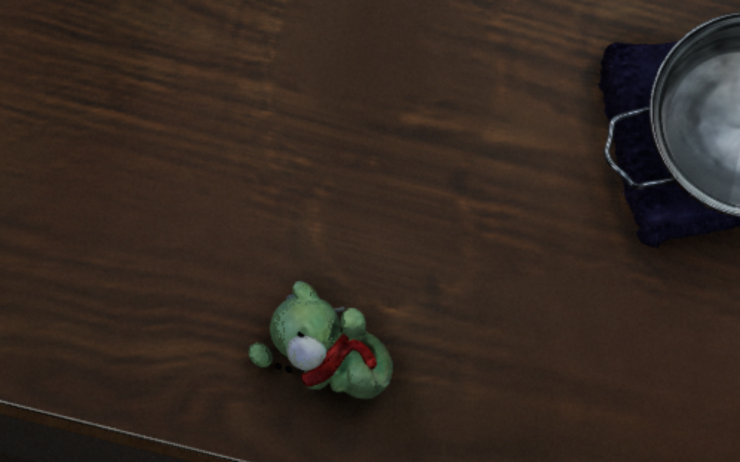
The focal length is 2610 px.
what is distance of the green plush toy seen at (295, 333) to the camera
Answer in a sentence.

The camera sees the green plush toy seen at (295, 333) at a depth of 1.22m.

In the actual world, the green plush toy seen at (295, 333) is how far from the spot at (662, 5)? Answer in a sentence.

Going straight from the green plush toy seen at (295, 333) to the spot at (662, 5) covers 0.25m.

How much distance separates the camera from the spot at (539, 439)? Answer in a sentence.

The range from the camera to the spot at (539, 439) is 1.24m.

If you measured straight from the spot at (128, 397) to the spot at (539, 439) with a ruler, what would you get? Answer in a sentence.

Between the spot at (128, 397) and the spot at (539, 439), the distance is 0.20m.

